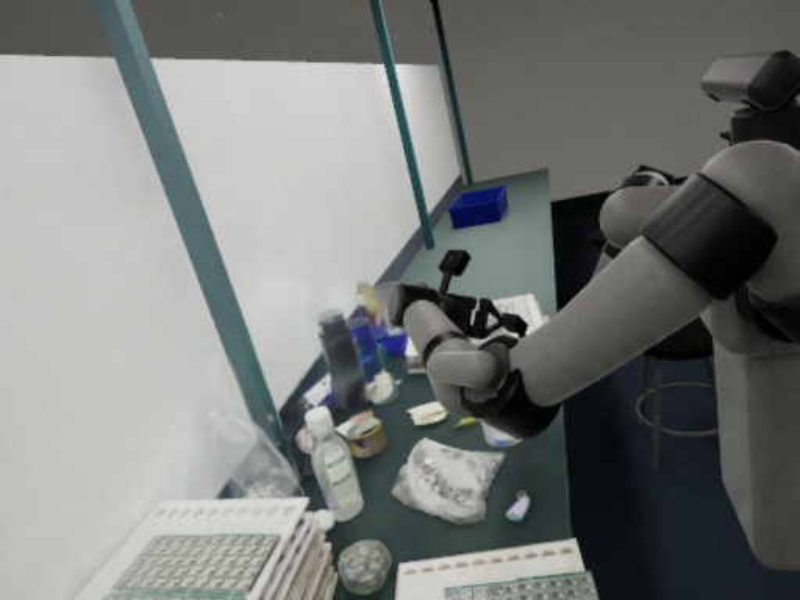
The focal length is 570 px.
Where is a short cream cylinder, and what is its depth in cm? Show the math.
Location: (380, 389)
Endpoints: (378, 373), (386, 403)
Span in pixels = √((386 − 378)² + (403 − 373)²) = 31 px
Real span ≈ 8.2 cm
Depth = focal length × real span / span in pixels = 570 × 8.2 / 31 = 150.8 cm
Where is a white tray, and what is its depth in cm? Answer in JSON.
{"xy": [467, 558], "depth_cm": 91.3}
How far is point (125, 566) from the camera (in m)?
0.84
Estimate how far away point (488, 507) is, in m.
1.03
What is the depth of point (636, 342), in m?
0.47
